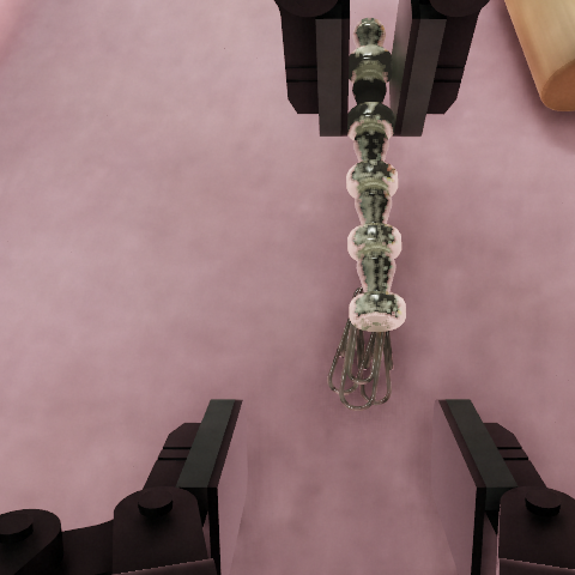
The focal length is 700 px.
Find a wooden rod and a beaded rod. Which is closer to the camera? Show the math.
Wooden rod: at (572, 37), depth: about 19.4 cm
Beaded rod: at (368, 70), depth: about 16.8 cm
Depths: 16.8 < 19.4
Answer: beaded rod
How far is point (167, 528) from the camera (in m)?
0.097
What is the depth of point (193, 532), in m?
0.096
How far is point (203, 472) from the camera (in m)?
0.114
